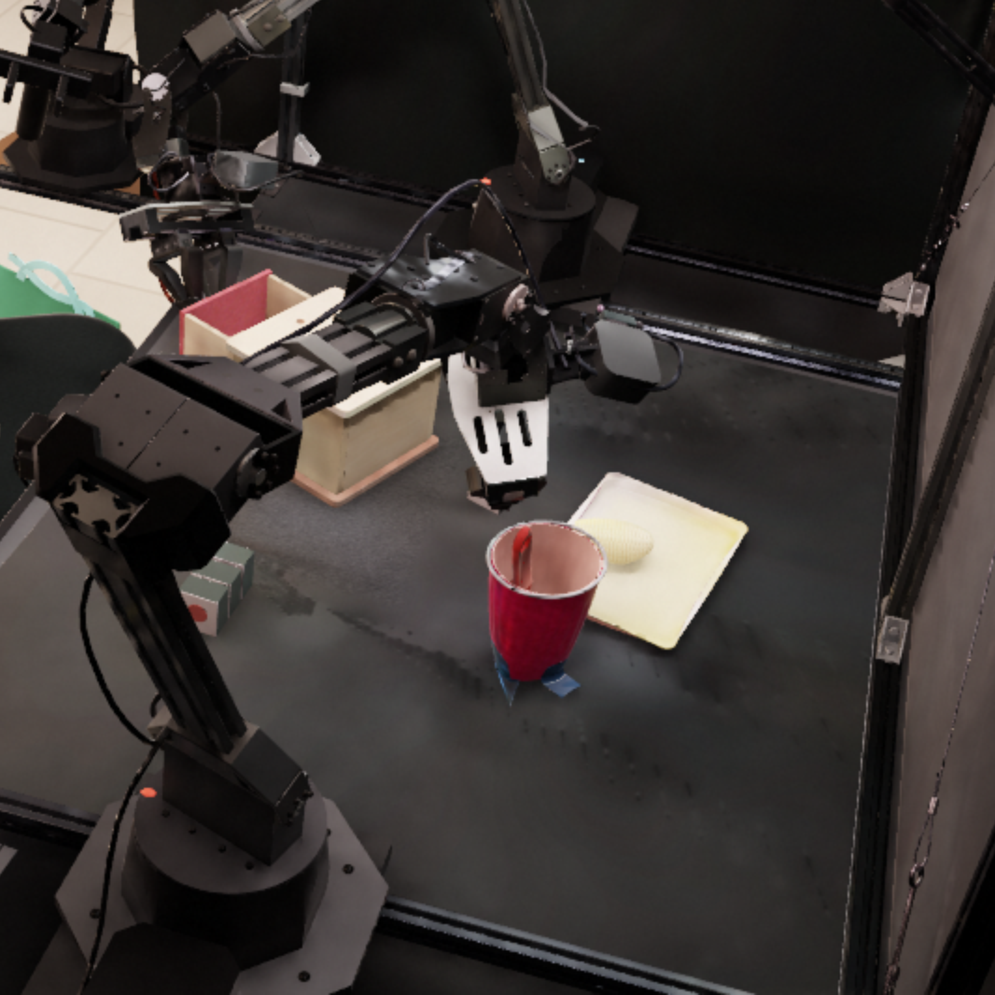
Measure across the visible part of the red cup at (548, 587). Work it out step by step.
Actual size ≈ 13.9 cm
Endpoints: (545, 520), (553, 692)
Size in pixels = √((553 - 545)² + (692 - 520)²) = 172 px
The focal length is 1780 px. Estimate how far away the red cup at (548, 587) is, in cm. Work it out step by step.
Distance from the camera = focal length · actual size / size in pixels = 1780 · 13.9 / 172 = 143.8 cm
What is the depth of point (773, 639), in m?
1.525
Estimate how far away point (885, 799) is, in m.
1.360
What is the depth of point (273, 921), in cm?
112.5
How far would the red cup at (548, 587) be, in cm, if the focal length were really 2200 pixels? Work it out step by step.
Distance from the camera = focal length · actual size / size in pixels = 2200 · 13.9 / 172 = 177.8 cm
